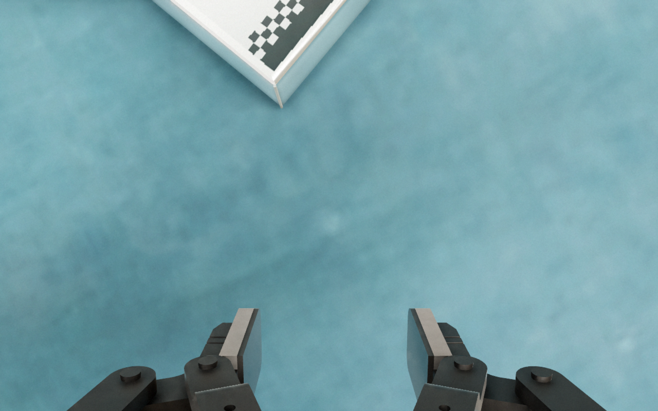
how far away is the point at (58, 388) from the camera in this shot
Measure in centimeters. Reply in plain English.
The camera sees the point at (58, 388) at a depth of 32.3 cm.
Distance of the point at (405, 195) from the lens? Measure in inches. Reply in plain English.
The camera is separated from the point at (405, 195) by 13.0 in.
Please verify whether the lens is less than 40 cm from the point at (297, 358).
yes
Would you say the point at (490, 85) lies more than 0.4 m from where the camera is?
no
